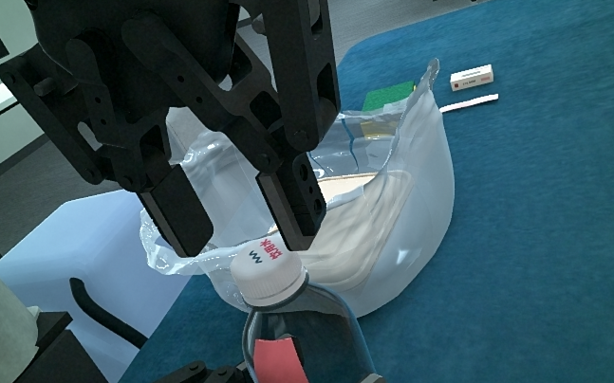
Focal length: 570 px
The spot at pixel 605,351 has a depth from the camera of fourteen inches.
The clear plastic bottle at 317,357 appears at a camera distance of ten inches.
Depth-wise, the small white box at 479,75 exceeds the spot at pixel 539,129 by six inches.
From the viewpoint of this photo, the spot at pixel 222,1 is seven inches away.
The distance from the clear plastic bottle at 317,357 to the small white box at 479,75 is twenty-five inches.
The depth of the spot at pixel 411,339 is seventeen inches.
